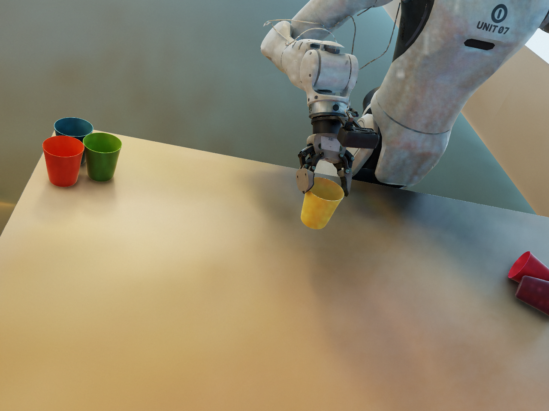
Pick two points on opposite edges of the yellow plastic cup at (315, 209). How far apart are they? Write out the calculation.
True size ≈ 10.5 cm
Opposite edges: (306, 226), (332, 181)
Size in the image = sqrt((332 - 306)^2 + (226 - 181)^2) = 52 px
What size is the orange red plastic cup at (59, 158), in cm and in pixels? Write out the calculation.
True size ≈ 10.5 cm
Opposite edges: (54, 185), (65, 135)
Size in the image = sqrt((65 - 54)^2 + (185 - 135)^2) = 51 px
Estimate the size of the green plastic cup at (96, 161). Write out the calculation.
True size ≈ 10.4 cm
Opposite edges: (92, 179), (105, 133)
Size in the image = sqrt((105 - 92)^2 + (179 - 133)^2) = 48 px
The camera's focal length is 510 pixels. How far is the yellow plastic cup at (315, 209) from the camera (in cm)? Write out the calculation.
Distance = focal length * true size / size in the image = 510 * 10.5 / 52 = 103.0 cm
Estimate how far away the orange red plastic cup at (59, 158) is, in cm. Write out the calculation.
Distance = focal length * true size / size in the image = 510 * 10.5 / 51 = 105.0 cm
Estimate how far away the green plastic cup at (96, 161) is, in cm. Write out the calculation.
Distance = focal length * true size / size in the image = 510 * 10.4 / 48 = 110.5 cm
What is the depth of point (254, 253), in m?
1.039
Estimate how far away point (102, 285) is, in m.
0.874
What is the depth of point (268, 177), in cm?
127.5
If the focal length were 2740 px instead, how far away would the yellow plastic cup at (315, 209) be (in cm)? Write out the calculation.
Distance = focal length * true size / size in the image = 2740 * 10.5 / 52 = 553.3 cm
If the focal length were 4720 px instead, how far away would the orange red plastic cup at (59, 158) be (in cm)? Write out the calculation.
Distance = focal length * true size / size in the image = 4720 * 10.5 / 51 = 971.8 cm
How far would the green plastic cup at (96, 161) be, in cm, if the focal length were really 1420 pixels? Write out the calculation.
Distance = focal length * true size / size in the image = 1420 * 10.4 / 48 = 307.7 cm
